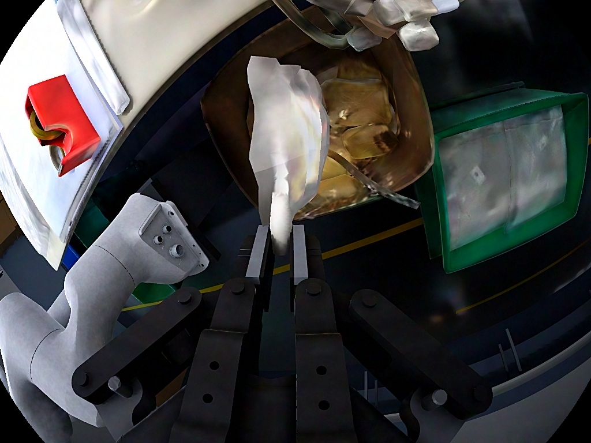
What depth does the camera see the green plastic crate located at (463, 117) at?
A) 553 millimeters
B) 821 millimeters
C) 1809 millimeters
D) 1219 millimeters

A

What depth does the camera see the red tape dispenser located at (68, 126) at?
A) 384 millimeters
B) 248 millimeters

B

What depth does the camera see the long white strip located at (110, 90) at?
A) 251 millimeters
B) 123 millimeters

A

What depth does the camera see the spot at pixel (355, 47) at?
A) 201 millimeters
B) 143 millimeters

A

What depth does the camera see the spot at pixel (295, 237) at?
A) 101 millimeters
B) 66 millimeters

A

